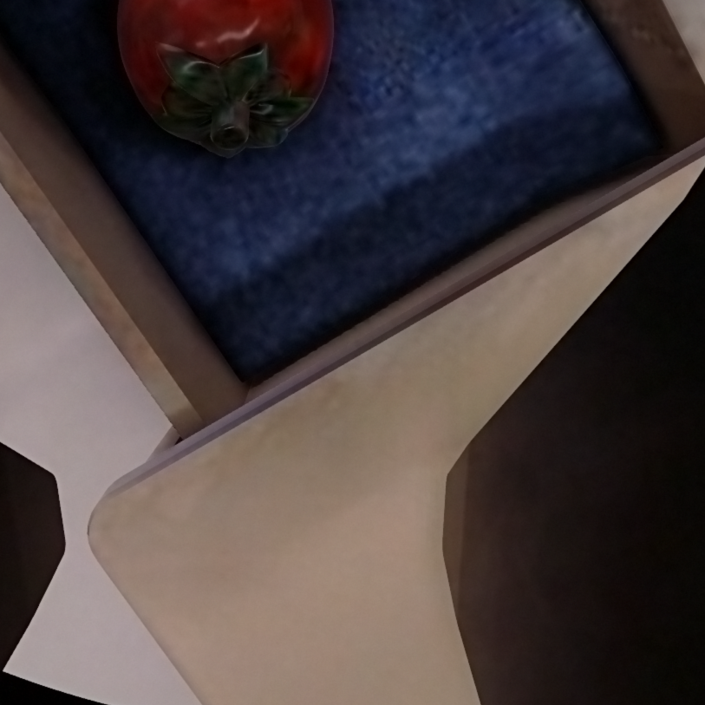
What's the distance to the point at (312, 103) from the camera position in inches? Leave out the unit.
6.2

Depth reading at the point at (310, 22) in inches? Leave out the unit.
5.7

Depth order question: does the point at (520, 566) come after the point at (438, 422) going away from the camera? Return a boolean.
false

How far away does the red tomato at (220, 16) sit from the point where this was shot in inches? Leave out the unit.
5.4

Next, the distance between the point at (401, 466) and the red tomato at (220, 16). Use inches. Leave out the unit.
3.1

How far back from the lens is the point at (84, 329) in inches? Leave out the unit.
9.0

